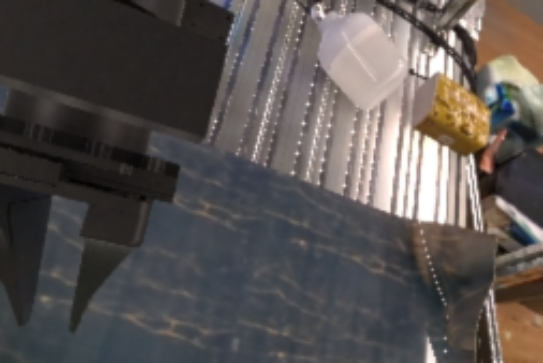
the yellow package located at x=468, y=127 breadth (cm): 9.6
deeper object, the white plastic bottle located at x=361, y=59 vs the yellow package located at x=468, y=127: yellow package
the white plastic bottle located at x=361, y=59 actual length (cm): 17.2
